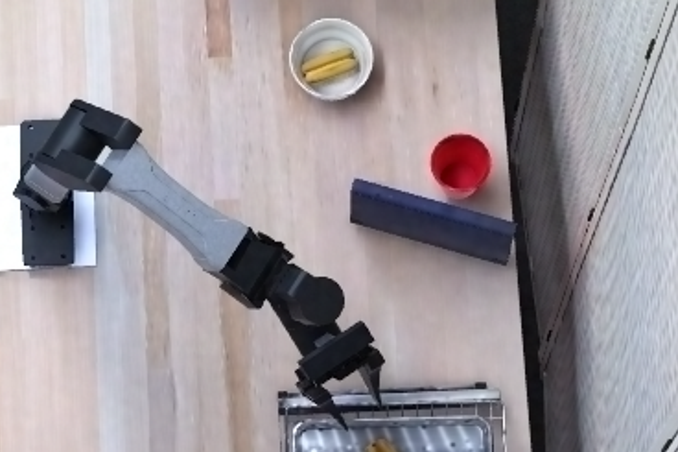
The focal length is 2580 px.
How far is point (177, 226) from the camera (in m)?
3.036
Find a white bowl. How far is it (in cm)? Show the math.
Pixel: (310, 45)
Edges: (302, 29), (361, 88)
Size in pixels = sqrt((361 - 302)**2 + (88 - 29)**2) = 83 px
Real size ~ 11.4 cm
Distance = focal length * real size / size in pixels = 2580 * 11.4 / 83 = 354.4 cm
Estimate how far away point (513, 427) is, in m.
3.367
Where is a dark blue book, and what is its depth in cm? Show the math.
Pixel: (382, 213)
Edges: (350, 199), (512, 244)
Size in pixels = sqrt((512 - 350)**2 + (244 - 199)**2) = 168 px
Real size ~ 21.6 cm
Distance = focal length * real size / size in pixels = 2580 * 21.6 / 168 = 331.7 cm
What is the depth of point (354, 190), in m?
3.292
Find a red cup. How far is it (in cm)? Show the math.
Pixel: (467, 155)
Edges: (438, 185), (481, 142)
Size in pixels = sqrt((481 - 438)**2 + (185 - 142)**2) = 61 px
Real size ~ 8.1 cm
Distance = focal length * real size / size in pixels = 2580 * 8.1 / 61 = 342.6 cm
